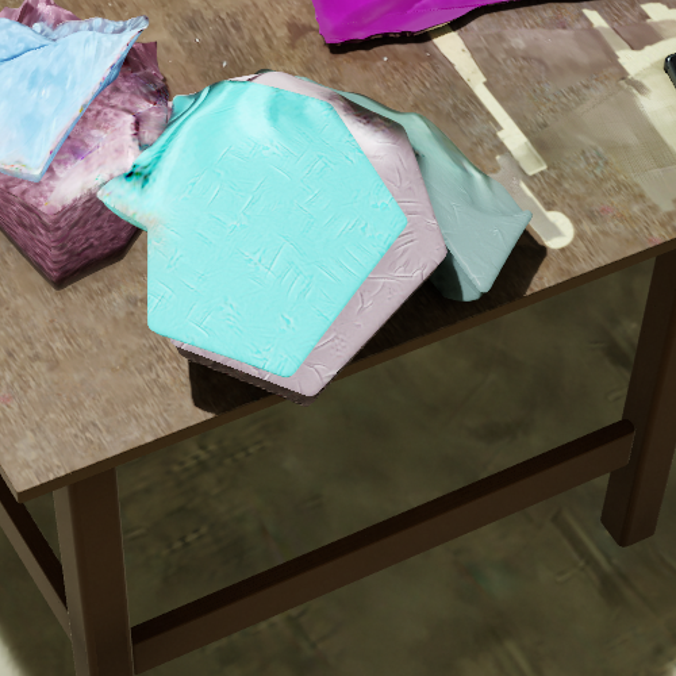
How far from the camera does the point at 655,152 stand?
99.84 inches

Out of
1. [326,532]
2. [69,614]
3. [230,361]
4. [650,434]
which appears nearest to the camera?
[230,361]

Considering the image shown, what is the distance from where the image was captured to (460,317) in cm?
242.8

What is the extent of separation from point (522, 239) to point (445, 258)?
4.43 inches

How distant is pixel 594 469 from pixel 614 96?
60.3cm

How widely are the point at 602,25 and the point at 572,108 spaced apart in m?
0.11

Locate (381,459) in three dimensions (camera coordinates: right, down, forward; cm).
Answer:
(5.3, 14.6, 328.2)

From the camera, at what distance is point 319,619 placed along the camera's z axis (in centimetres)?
316.0

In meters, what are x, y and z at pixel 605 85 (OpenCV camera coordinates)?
(0.254, -0.240, 2.578)

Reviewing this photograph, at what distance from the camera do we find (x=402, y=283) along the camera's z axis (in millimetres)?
2321

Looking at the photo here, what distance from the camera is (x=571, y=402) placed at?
3.33 m

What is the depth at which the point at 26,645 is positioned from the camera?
123.33 inches

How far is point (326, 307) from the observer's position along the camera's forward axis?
2.26 m

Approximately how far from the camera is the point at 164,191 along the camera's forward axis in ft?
7.57

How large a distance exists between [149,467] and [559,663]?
54.7 cm

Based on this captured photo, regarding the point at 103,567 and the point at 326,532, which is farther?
the point at 326,532

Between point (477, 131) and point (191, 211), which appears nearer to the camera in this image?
point (191, 211)
